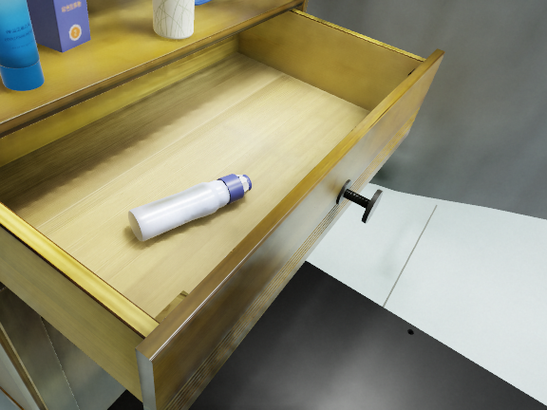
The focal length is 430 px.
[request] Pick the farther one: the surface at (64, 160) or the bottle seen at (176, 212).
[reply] the surface at (64, 160)
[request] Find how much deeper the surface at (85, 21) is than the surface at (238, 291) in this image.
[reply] About 0.135 m.
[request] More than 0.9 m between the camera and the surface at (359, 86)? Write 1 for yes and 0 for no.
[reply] 0
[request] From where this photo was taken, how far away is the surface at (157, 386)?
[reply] About 0.257 m from the camera.
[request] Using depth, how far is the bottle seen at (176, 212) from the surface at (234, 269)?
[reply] approx 0.168 m
